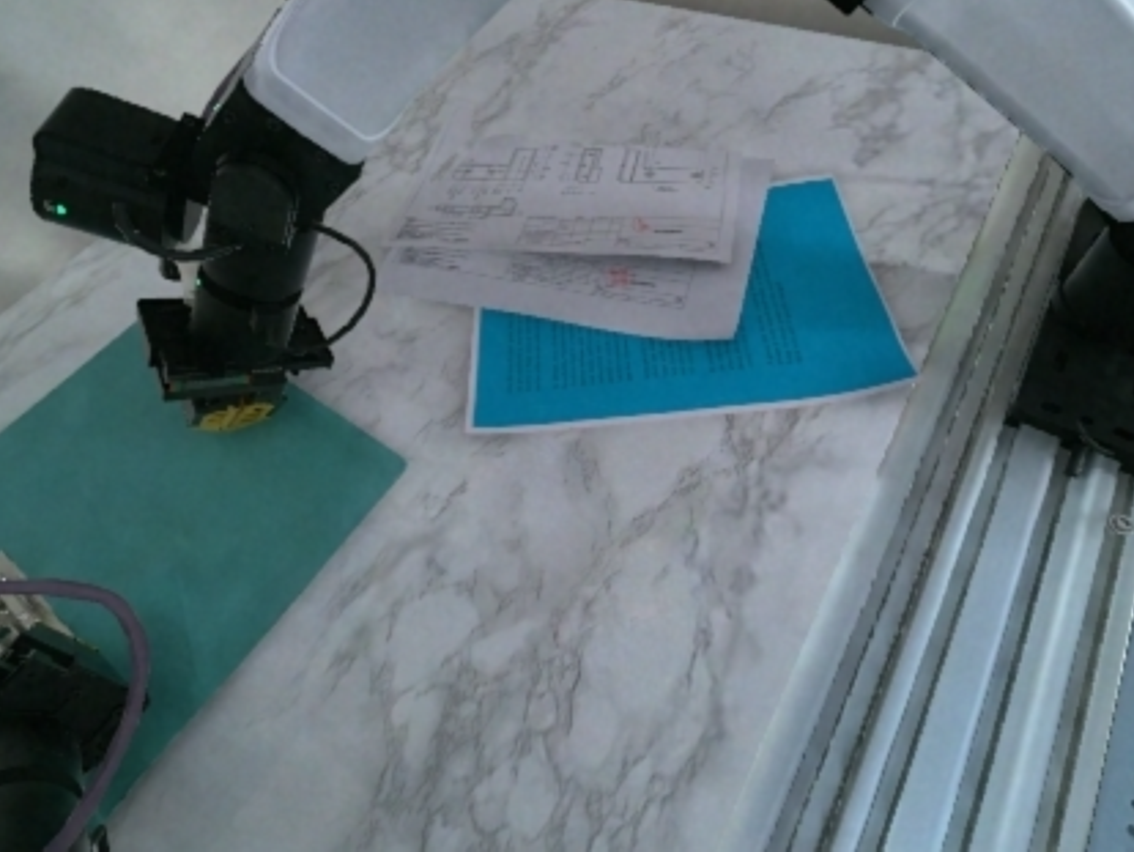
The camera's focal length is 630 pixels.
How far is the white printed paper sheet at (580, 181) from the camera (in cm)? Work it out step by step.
Actual size: about 29.6 cm
Endpoints: (419, 173), (739, 189)
Apparent size = sqrt((739 - 419)^2 + (189 - 173)^2) = 320 px
Distance = focal length * actual size / apparent size = 630 * 29.6 / 320 = 58.3 cm
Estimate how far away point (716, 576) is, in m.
0.357
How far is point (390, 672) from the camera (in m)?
0.353
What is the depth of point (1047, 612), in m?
0.325
